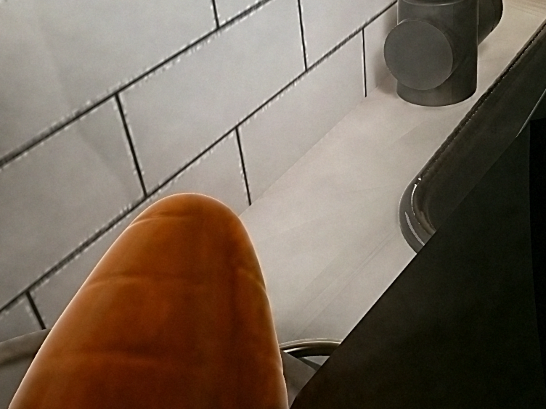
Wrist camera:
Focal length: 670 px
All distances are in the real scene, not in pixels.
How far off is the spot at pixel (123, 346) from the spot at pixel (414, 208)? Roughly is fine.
18 cm.
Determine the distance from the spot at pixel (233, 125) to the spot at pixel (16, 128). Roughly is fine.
9 cm.
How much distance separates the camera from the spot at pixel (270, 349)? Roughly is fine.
8 cm.
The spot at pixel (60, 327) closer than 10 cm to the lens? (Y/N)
Y.
